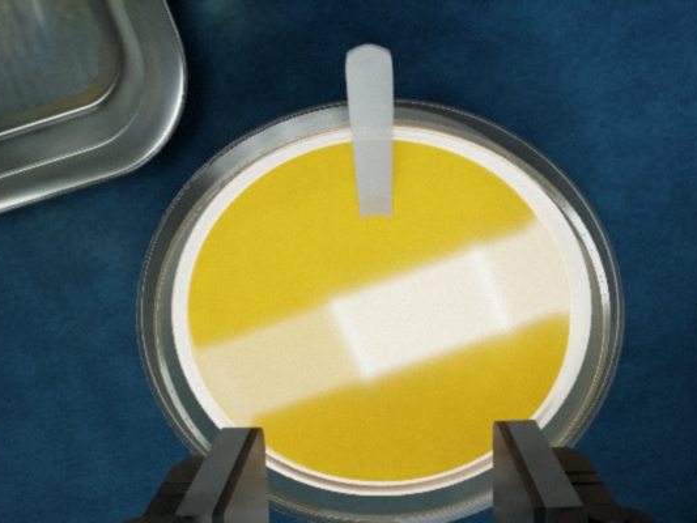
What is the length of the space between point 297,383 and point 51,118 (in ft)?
0.358

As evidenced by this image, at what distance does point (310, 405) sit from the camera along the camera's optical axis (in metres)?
0.258

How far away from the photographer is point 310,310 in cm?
24.5

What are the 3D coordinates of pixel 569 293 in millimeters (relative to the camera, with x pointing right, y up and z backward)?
(60, -9, -241)

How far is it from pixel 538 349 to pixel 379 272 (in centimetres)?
5.0

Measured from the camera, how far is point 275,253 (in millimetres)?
238

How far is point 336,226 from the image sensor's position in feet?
0.769

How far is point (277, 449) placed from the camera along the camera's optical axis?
10.39 inches

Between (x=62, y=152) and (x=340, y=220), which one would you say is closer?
(x=340, y=220)

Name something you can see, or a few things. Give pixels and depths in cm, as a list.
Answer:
- white spoon (379, 107): 20.6 cm

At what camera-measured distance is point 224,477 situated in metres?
0.130

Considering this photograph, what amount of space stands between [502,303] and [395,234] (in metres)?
0.036

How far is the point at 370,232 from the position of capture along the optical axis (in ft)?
0.771

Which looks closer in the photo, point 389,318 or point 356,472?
point 389,318

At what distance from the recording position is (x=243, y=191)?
9.09 inches

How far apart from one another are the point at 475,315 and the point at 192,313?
0.256 feet

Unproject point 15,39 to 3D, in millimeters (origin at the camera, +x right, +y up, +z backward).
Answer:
(-97, 64, -260)

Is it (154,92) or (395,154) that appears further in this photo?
(154,92)
